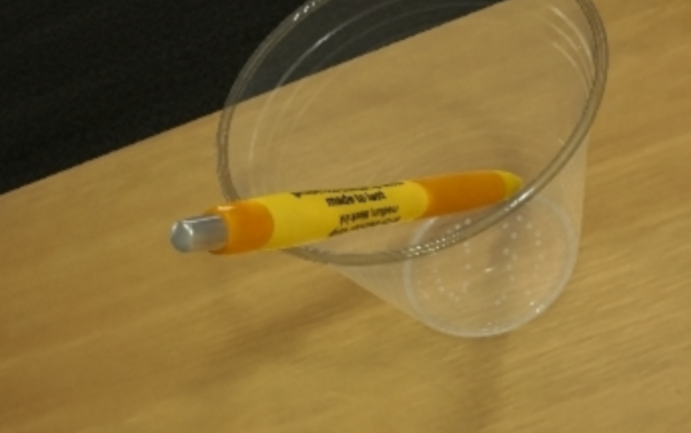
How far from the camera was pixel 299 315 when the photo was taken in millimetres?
322

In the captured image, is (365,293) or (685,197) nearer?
(685,197)

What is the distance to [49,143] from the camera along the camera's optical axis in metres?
1.60

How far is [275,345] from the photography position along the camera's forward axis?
319mm

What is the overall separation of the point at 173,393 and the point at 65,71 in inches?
56.61

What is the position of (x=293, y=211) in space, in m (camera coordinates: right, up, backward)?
(-0.011, 0.001, -0.223)

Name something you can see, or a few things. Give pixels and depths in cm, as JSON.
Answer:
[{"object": "yellow pen", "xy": [489, 187], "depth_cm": 29.1}]

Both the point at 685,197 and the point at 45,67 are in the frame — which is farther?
the point at 45,67

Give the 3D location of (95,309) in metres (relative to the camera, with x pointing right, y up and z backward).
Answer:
(-0.080, -0.030, -0.356)

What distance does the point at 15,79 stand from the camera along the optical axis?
172.0 cm

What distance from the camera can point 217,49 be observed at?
1.58 meters

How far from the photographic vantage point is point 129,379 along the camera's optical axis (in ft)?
1.09

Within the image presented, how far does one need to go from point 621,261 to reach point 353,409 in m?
0.08

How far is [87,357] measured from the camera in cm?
34.5

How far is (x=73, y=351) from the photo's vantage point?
0.35 metres

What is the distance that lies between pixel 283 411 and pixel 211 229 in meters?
0.11

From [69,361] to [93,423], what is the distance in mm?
27
